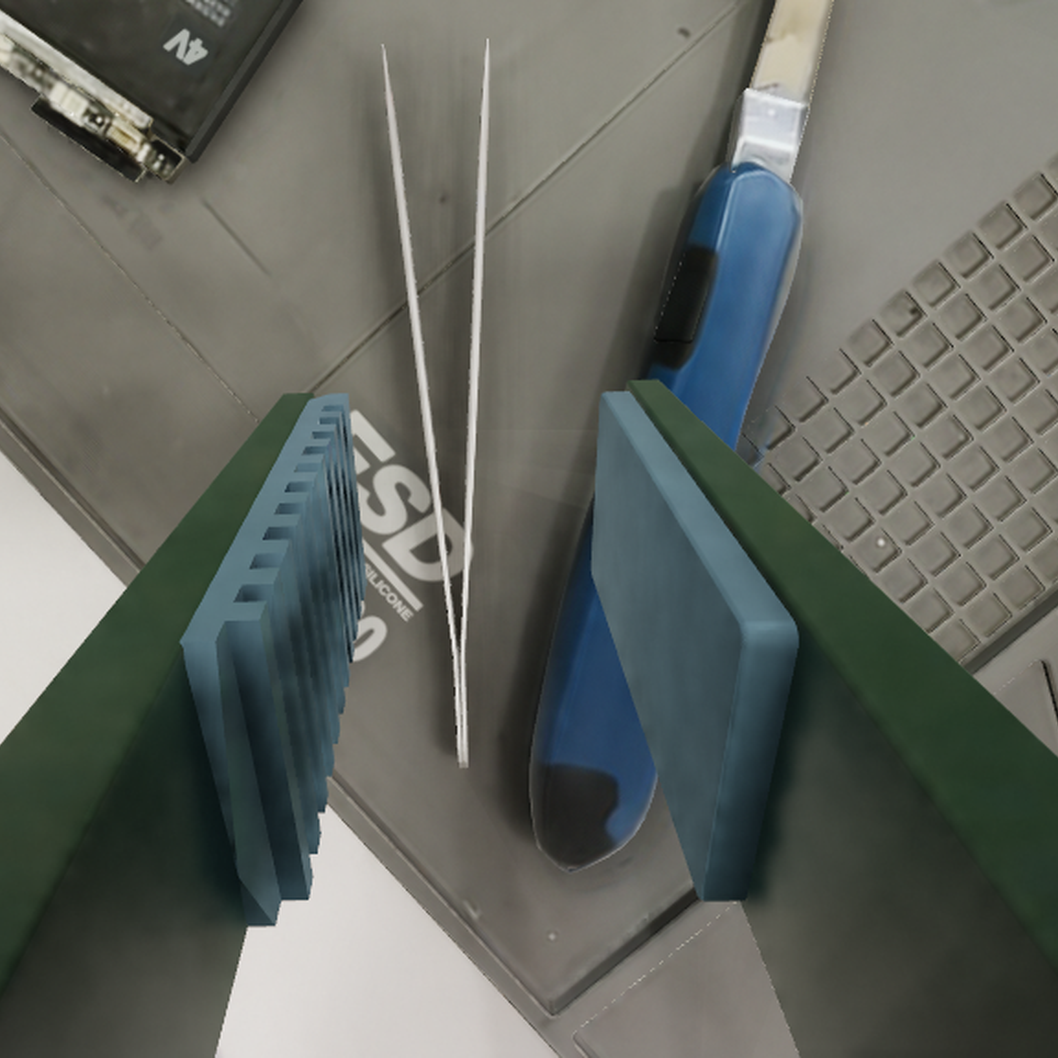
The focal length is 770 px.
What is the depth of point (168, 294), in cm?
14.8
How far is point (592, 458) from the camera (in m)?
0.148
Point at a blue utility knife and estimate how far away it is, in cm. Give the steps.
Pixel: (742, 258)
Endpoints: (694, 196), (802, 232)
Apparent size = sqrt((802 - 694)^2 + (232 - 196)^2) = 114 px
Physical size: about 2.0 cm
Distance from the camera = focal length * physical size / apparent size = 770 * 2.0 / 114 = 13.5 cm
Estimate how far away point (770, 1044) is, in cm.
15.7
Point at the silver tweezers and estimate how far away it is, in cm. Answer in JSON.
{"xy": [412, 289], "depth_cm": 13.9}
